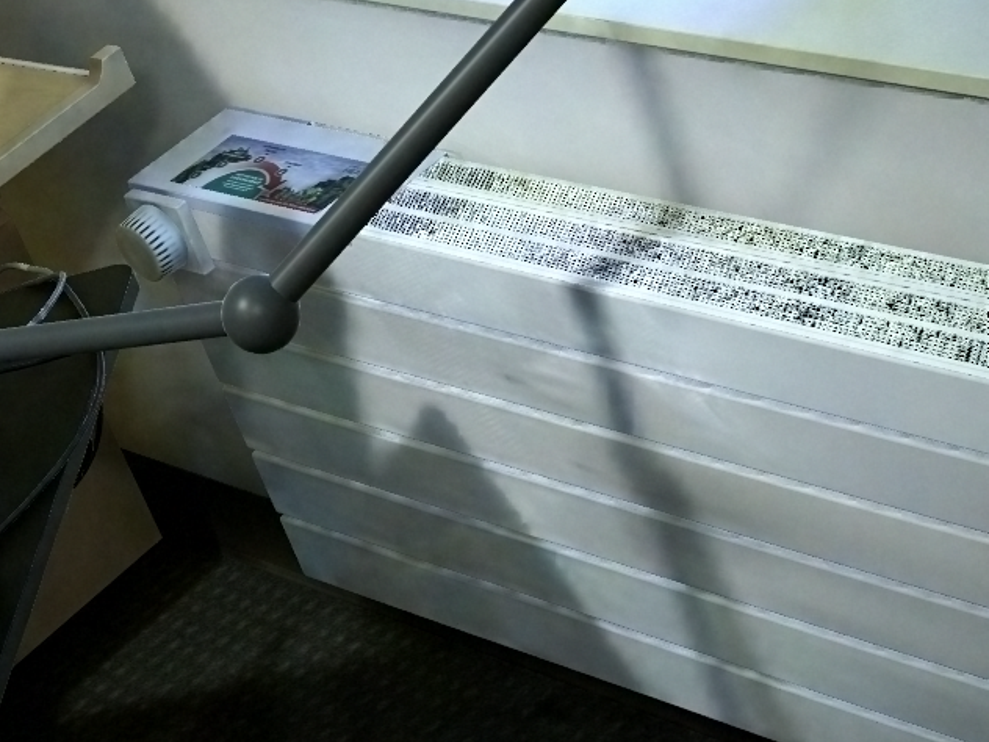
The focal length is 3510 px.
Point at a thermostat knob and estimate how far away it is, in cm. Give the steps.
Position in the image: (144, 251)
Edge pixels: (129, 215), (172, 272)
Size in pixels = sqrt((172 - 129)^2 + (272 - 215)^2) = 71 px
Actual size: about 6.2 cm
Distance = focal length * actual size / size in pixels = 3510 * 6.2 / 71 = 306.5 cm
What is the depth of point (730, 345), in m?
2.557
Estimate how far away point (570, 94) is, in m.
2.750
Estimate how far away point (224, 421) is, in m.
3.538
